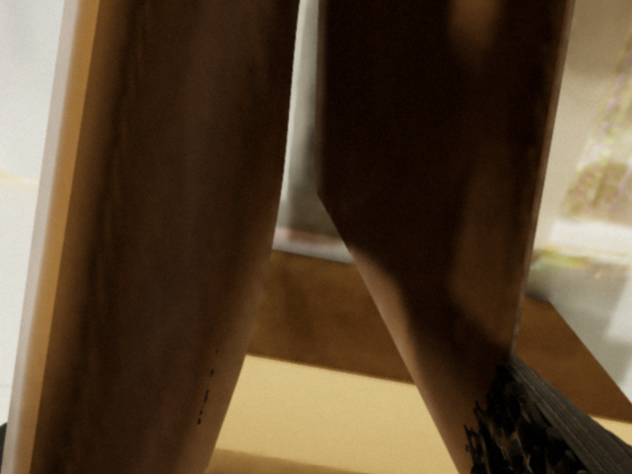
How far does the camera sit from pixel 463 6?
0.077 m

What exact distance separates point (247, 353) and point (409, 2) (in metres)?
0.194

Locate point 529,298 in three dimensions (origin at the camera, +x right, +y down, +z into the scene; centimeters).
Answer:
(18.0, 5.0, 36.5)

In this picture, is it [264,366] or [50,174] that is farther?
[264,366]

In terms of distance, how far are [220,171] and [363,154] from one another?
0.402 feet

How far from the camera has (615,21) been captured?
281 mm

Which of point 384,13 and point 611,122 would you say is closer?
point 384,13

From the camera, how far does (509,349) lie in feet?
0.249

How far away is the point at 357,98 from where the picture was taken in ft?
0.595

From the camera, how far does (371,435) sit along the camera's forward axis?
10.19 inches

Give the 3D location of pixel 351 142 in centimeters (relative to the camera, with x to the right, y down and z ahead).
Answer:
(1.7, -4.4, 19.7)

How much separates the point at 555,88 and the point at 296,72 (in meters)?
0.283

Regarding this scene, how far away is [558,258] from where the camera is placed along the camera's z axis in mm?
352

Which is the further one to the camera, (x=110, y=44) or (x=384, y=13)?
(x=384, y=13)

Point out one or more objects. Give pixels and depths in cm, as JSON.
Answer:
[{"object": "brown folded strip", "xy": [149, 302], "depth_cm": 3.6}]

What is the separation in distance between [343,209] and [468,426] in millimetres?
145

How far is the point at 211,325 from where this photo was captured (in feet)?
0.285

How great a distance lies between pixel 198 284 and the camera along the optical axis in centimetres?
6.1
